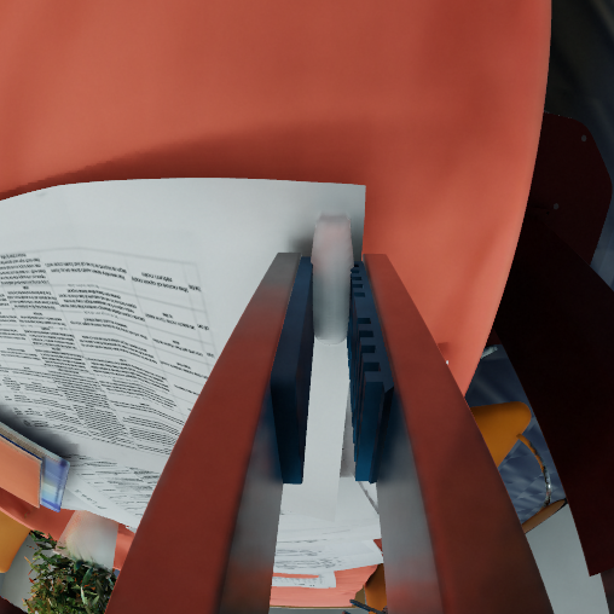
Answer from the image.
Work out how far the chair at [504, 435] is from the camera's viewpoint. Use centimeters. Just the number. 72.6
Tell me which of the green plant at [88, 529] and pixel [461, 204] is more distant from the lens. green plant at [88, 529]
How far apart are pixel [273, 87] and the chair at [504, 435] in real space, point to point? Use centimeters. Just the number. 90.5
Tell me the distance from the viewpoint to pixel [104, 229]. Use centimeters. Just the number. 10.6
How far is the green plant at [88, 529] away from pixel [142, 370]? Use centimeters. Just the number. 46.1
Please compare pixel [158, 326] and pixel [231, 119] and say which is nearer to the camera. pixel [231, 119]
